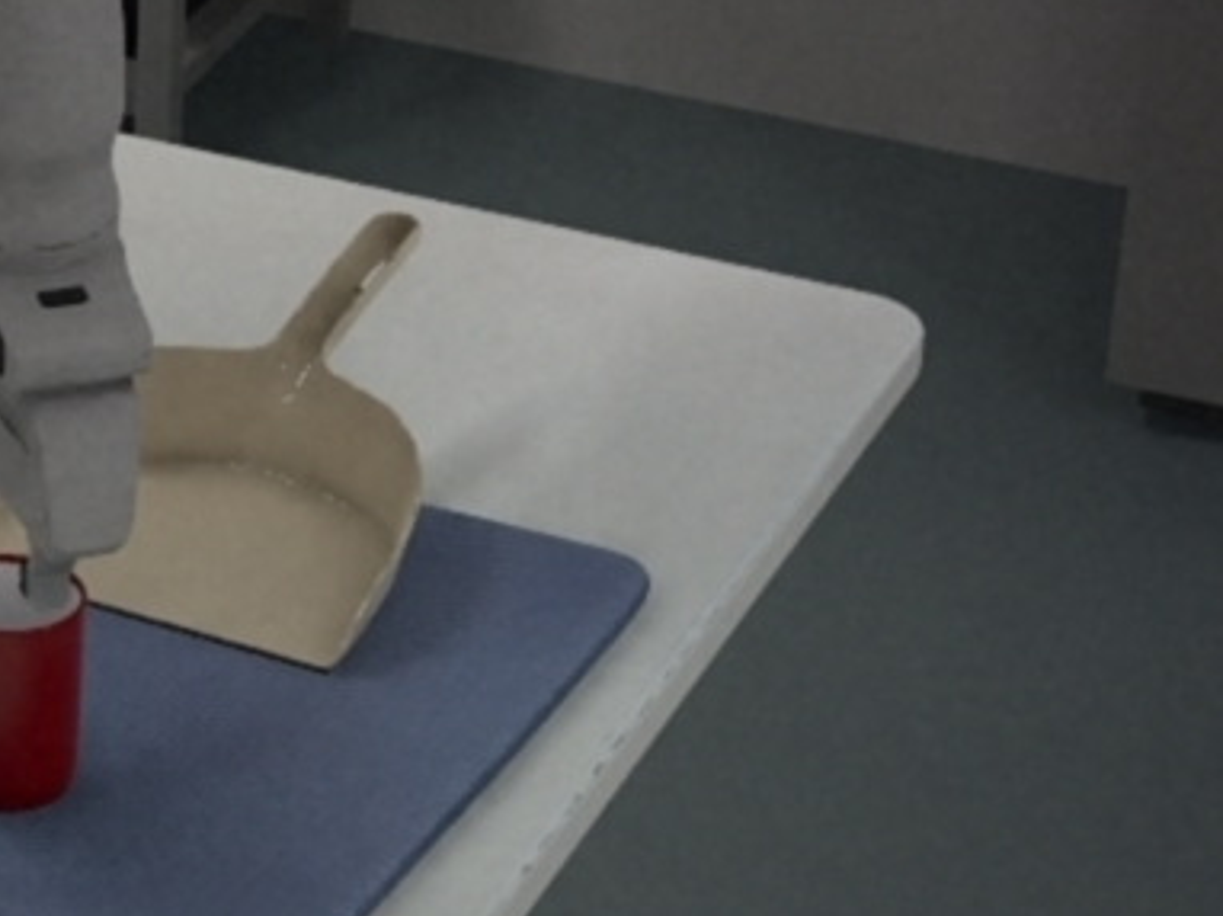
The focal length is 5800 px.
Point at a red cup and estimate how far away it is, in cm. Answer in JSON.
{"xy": [17, 725], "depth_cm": 253.3}
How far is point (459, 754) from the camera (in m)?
2.616
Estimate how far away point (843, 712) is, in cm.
411.1
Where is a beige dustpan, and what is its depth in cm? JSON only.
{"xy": [302, 523], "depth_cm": 278.8}
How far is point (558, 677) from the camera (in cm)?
267.9
